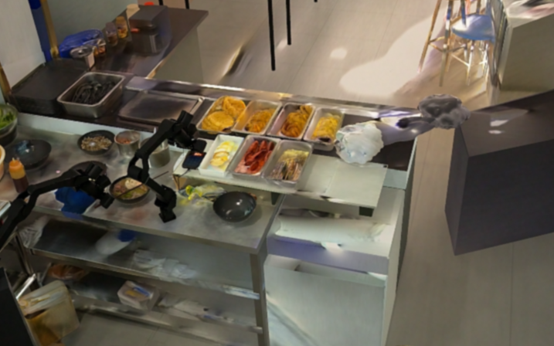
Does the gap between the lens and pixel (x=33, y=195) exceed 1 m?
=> yes
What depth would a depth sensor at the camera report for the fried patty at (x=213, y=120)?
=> 3.41 m
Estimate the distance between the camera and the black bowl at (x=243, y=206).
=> 3.08 m
